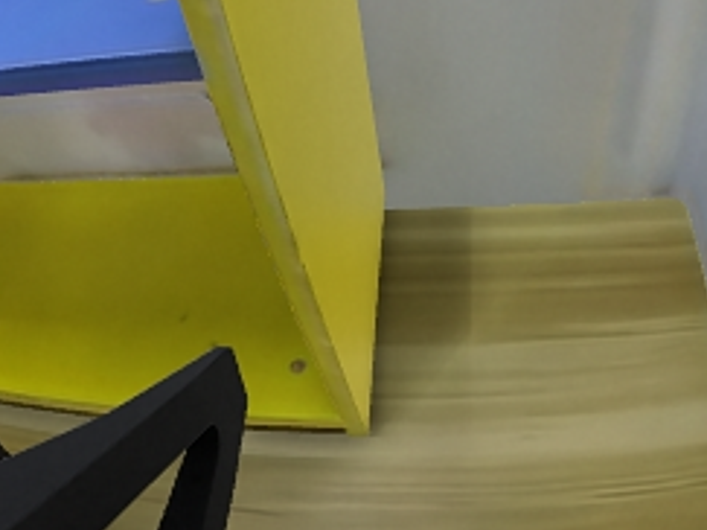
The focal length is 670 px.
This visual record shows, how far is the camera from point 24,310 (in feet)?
1.595

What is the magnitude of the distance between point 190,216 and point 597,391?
325 mm

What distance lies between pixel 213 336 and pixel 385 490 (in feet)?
0.500

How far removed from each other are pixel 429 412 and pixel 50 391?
26.2 centimetres

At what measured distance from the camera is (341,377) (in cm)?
35.6

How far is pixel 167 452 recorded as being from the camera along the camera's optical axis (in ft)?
0.311

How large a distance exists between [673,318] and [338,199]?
262mm

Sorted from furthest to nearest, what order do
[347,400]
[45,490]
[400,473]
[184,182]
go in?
[184,182] → [400,473] → [347,400] → [45,490]

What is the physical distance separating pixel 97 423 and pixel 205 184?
1.518ft

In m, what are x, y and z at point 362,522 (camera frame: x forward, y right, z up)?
(0.395, 0.002, -0.158)

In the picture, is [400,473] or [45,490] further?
[400,473]

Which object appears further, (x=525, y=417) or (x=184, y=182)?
(x=184, y=182)

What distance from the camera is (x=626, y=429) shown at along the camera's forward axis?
0.402m

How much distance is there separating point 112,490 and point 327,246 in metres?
0.242

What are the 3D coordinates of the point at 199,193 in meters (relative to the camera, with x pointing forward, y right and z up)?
(0.530, -0.124, 0.055)

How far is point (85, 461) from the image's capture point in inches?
3.02

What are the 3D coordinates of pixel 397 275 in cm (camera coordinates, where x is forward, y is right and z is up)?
(49.5, 3.2, -0.8)

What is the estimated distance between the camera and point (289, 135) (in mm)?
251

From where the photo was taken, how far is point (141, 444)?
0.088 m

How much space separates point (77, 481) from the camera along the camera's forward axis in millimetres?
73

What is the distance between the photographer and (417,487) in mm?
403

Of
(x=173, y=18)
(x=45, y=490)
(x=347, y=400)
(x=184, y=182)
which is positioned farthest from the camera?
(x=184, y=182)
